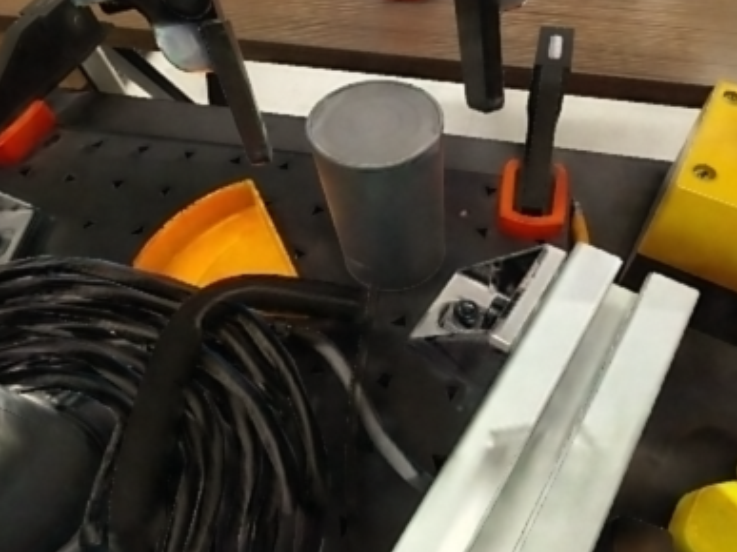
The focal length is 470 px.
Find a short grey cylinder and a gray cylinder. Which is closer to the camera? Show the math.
Short grey cylinder: at (4, 497), depth ≈ 10.6 cm
Gray cylinder: at (383, 134), depth ≈ 14.5 cm
Compare the depths: 10.6 < 14.5
Answer: short grey cylinder
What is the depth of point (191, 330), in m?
0.138
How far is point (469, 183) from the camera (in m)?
0.222
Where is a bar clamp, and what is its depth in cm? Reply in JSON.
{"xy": [536, 216], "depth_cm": 19.6}
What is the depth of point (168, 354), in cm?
13.4
